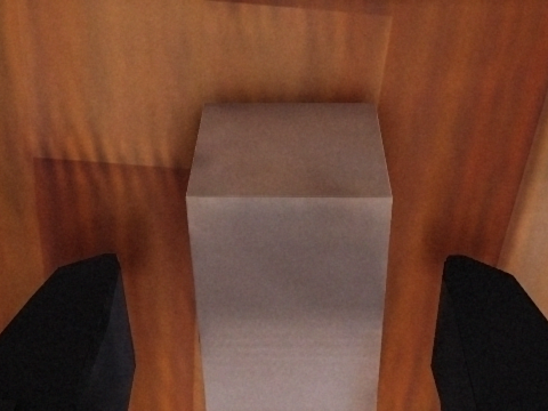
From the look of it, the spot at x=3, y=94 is 14 cm from the camera.
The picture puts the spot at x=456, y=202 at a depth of 15 cm.
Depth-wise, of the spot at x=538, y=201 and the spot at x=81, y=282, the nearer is the spot at x=81, y=282.
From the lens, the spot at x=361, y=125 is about 13 cm away.
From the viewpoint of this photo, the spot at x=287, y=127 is 13 cm away.
